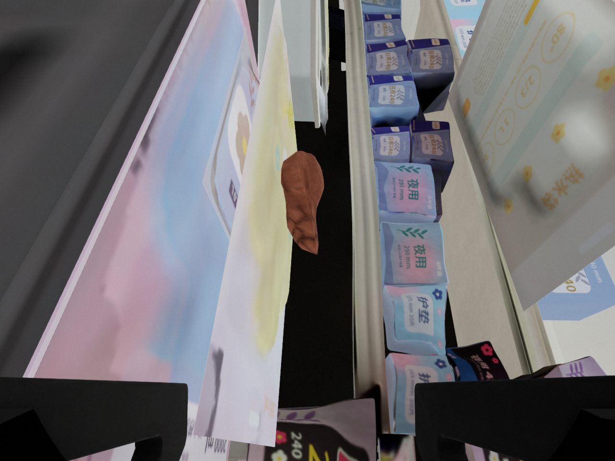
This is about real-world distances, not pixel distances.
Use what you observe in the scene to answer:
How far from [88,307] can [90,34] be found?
196 millimetres

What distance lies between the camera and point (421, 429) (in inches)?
3.15

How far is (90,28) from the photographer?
0.222m

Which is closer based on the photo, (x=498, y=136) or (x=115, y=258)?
(x=115, y=258)

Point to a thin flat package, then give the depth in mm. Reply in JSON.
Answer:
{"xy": [251, 331], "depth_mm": 179}

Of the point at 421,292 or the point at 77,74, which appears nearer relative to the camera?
the point at 77,74

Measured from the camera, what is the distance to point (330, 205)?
1119 millimetres

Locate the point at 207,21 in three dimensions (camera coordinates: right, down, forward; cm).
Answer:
(-6.7, -13.9, 22.5)

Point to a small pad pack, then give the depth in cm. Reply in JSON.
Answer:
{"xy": [422, 315], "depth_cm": 54.1}

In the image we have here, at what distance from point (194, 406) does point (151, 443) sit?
142 millimetres

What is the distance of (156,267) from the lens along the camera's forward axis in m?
0.159

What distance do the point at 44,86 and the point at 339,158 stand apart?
107.9 cm

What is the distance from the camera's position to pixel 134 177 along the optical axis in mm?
141

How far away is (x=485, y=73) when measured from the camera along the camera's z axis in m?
0.368

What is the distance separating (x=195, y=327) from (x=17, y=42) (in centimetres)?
21.5

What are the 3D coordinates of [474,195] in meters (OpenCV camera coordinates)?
(0.386, -0.080, 0.776)

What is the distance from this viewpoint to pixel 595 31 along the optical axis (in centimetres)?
22.6

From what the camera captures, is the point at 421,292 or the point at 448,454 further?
the point at 421,292

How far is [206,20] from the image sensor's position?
224 millimetres
